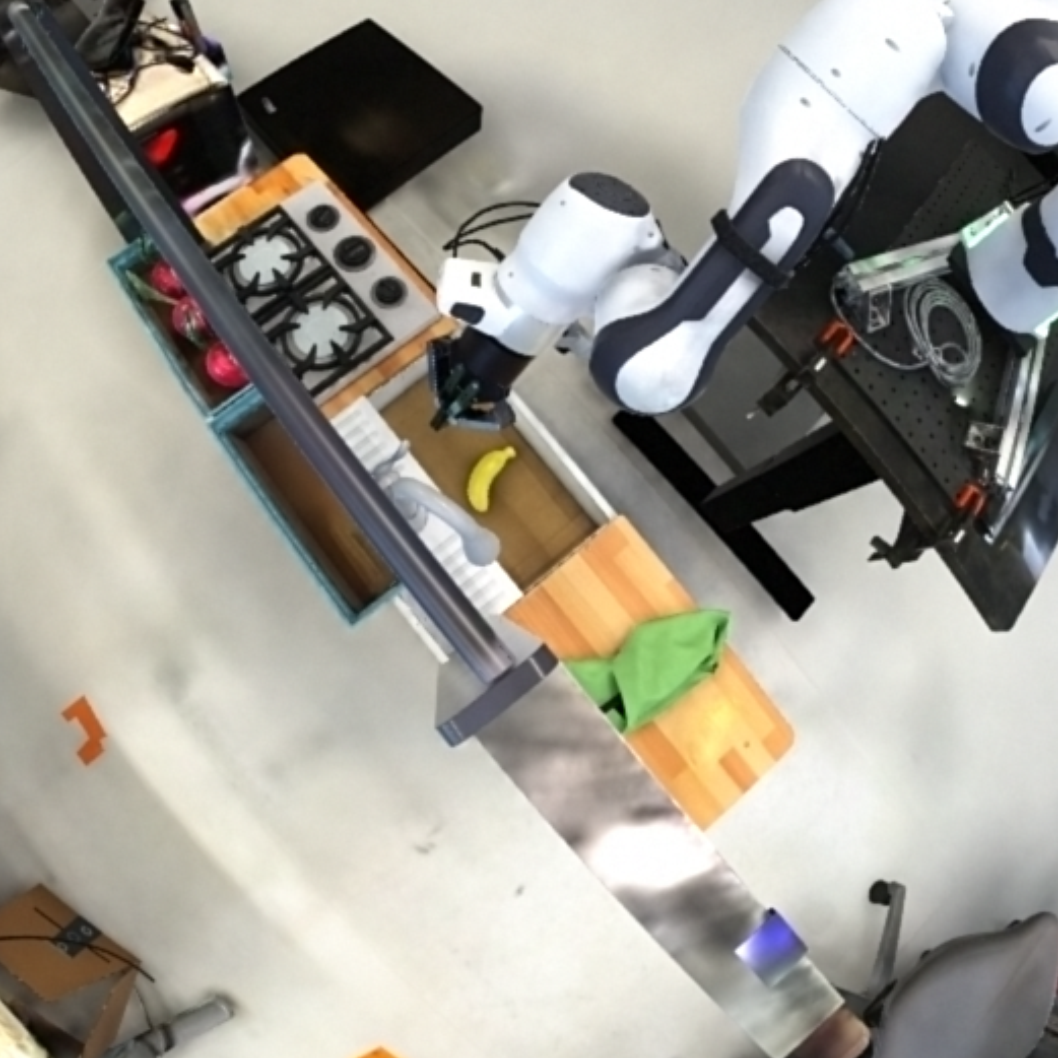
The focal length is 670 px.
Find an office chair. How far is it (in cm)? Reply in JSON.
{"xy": [918, 1032], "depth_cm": 63.8}
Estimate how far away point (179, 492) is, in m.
1.411
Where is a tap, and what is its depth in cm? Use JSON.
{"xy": [441, 506], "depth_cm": 60.5}
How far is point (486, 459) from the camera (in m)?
0.902
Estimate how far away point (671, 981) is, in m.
1.113
